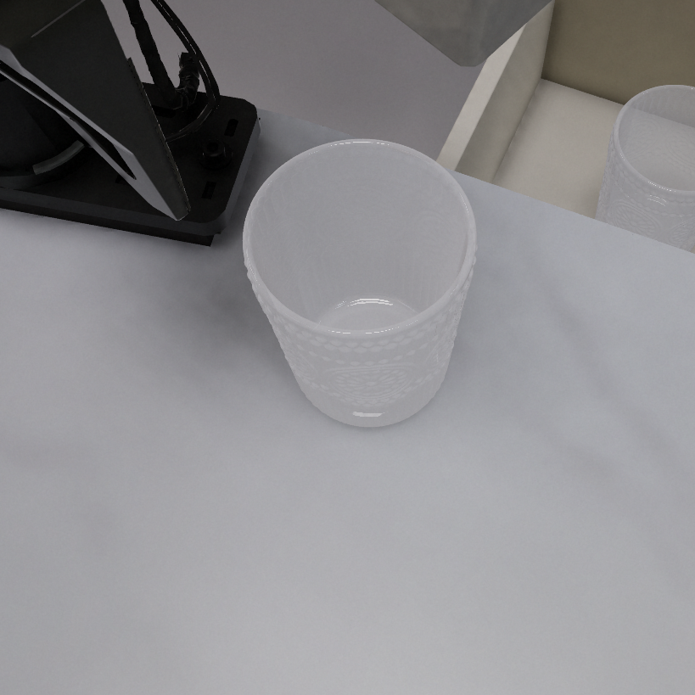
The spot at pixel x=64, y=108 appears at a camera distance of 236mm.
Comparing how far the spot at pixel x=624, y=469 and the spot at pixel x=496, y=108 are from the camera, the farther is the spot at pixel x=496, y=108.
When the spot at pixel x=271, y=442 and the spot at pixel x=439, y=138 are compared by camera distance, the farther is the spot at pixel x=439, y=138.
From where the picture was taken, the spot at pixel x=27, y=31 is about 179mm away.
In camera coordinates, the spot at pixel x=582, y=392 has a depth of 383mm.
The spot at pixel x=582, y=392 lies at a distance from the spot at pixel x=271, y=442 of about 133mm.
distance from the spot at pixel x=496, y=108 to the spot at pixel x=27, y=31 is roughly 403mm
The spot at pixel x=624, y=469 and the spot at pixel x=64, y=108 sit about 251mm from each other.
